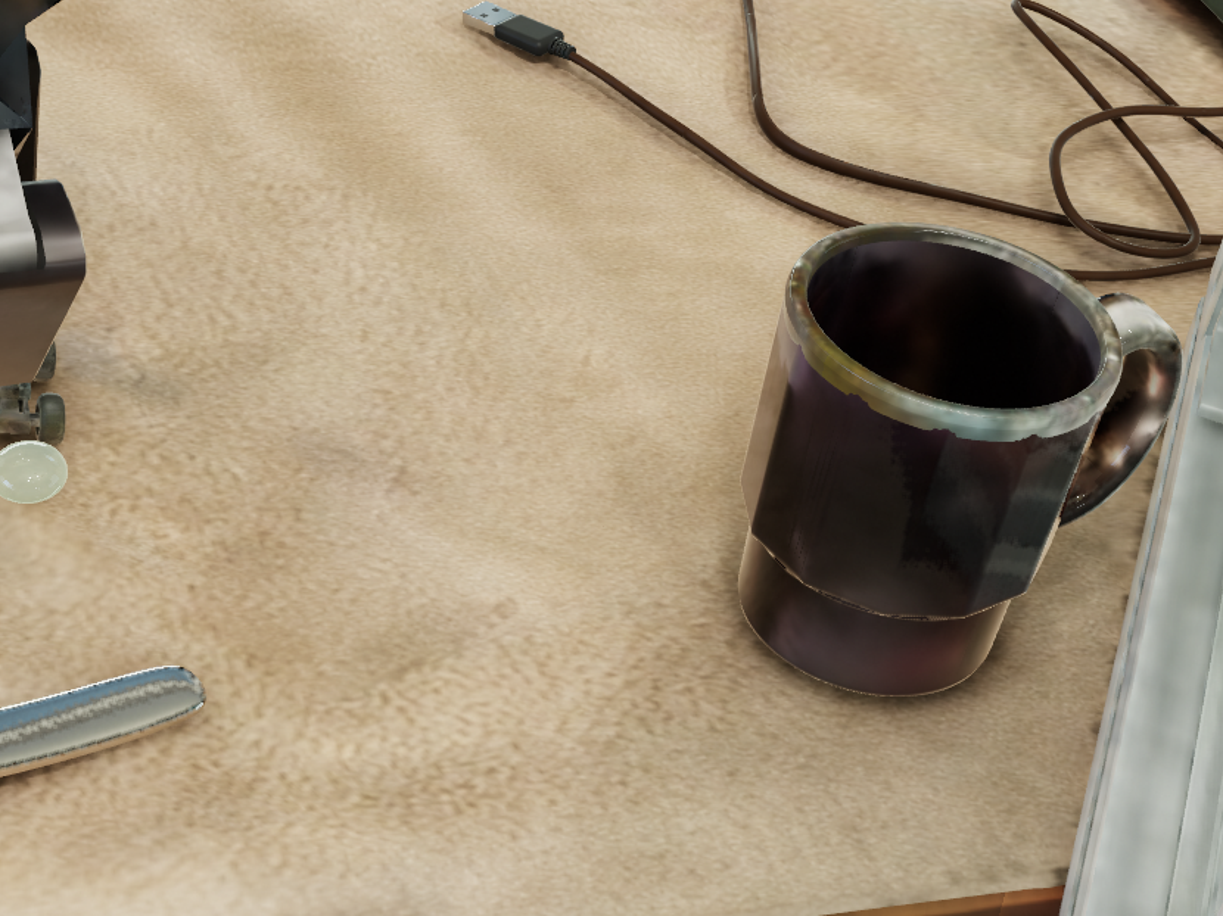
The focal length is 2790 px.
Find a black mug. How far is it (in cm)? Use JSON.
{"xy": [1020, 398], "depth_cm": 64.6}
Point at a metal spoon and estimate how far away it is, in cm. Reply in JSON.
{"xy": [9, 745], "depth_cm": 56.1}
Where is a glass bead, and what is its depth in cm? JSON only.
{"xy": [18, 470], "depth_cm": 62.9}
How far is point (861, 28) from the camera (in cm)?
90.7
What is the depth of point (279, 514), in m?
0.65
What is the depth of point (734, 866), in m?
0.58
